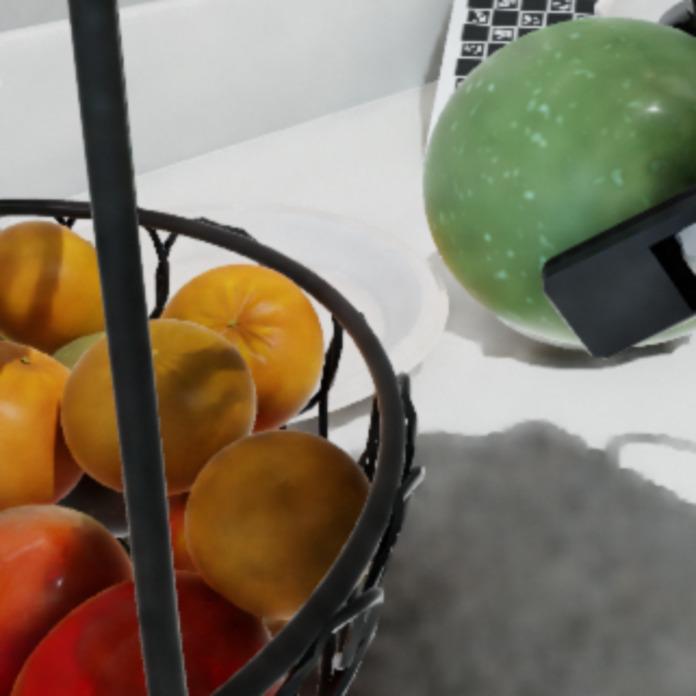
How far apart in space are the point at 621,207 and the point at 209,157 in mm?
601

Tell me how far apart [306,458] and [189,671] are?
0.058 m

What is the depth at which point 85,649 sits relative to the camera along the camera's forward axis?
29.5 cm

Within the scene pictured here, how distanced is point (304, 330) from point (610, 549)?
15.0cm

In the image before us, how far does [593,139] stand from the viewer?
0.696ft

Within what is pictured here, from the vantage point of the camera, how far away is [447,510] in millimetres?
467

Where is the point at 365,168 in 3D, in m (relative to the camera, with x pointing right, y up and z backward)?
(0.011, 0.117, -0.770)

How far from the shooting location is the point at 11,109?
0.679 metres

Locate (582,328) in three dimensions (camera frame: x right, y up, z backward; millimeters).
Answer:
(43, 4, -220)

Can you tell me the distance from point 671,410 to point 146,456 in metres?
0.358

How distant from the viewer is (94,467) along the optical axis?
33.8 centimetres

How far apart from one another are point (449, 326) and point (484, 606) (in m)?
0.195

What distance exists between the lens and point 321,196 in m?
0.730

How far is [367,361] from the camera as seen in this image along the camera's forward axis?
358 mm

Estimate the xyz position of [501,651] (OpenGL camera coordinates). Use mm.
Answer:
(51, -99, -404)

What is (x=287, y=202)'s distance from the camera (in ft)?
2.369

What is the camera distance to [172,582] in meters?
0.224
